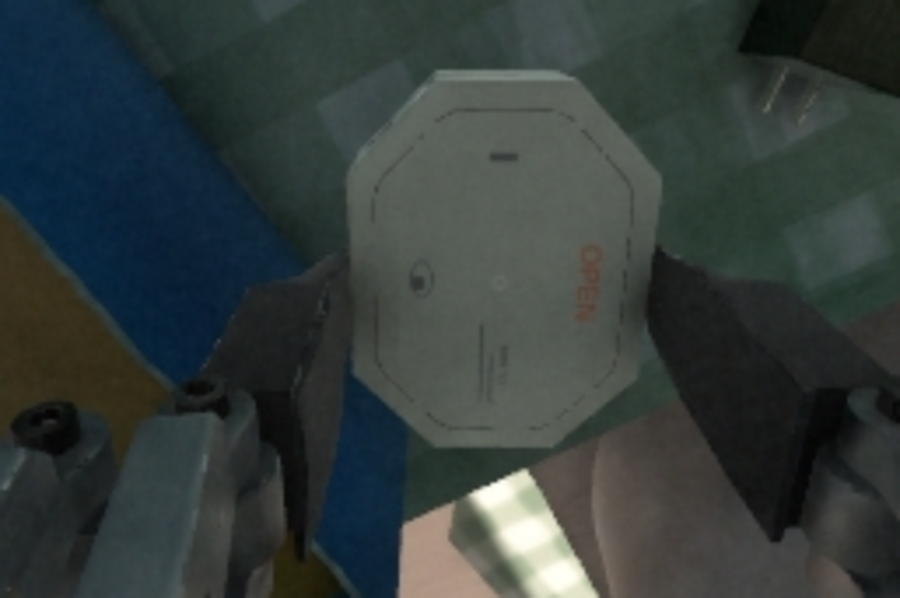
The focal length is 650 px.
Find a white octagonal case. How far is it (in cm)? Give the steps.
Position in the image: (513, 347)
Edges: (351, 258), (651, 258)
Span in pixels = 651 - 351 = 300 px
True span ≈ 5.2 cm
Distance = focal length · true span / span in pixels = 650 · 5.2 / 300 = 11.3 cm
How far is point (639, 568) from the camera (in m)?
0.40
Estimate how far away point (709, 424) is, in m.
0.09
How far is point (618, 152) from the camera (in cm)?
10.6
